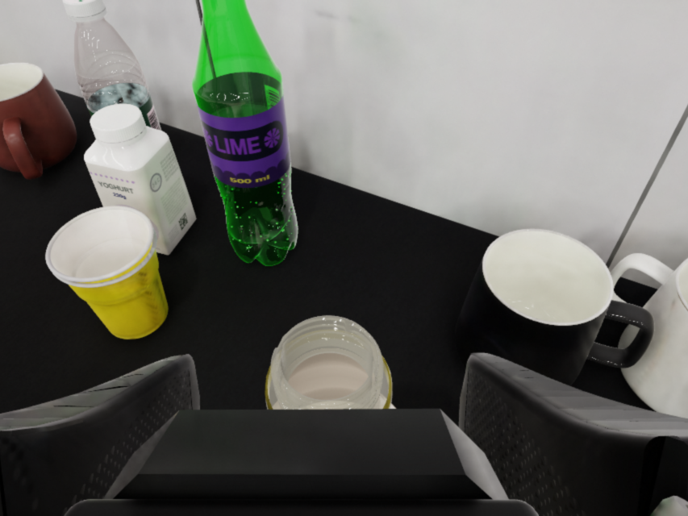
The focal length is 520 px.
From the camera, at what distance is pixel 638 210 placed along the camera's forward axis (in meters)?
0.41

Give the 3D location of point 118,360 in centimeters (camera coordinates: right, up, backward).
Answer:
(-17.5, -8.0, -40.3)

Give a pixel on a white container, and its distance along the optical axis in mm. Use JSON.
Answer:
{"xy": [122, 169], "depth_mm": 409}

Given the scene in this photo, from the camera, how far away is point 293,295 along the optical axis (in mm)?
445

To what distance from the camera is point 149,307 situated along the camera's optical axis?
400 mm

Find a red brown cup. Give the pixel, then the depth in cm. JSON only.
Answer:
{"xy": [6, 116], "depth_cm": 50.7}

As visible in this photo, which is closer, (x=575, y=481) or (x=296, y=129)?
(x=575, y=481)

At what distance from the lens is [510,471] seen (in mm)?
89

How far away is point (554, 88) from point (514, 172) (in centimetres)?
8.0

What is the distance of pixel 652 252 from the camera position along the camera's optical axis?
1.404 feet

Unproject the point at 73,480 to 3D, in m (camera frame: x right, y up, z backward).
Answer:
(-0.033, -0.027, -0.064)

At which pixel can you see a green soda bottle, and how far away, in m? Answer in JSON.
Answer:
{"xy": [256, 208], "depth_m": 0.409}

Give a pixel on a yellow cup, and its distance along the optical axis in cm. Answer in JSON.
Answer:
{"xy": [117, 301], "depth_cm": 37.2}

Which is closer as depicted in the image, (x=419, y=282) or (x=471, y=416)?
(x=471, y=416)

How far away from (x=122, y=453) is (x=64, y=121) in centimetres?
57.3

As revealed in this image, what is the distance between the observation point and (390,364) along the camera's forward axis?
0.40 meters

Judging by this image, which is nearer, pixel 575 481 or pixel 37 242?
pixel 575 481

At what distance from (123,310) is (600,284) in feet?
1.10

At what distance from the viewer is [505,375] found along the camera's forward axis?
96mm

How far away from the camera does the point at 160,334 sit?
419mm

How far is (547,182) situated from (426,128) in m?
0.11
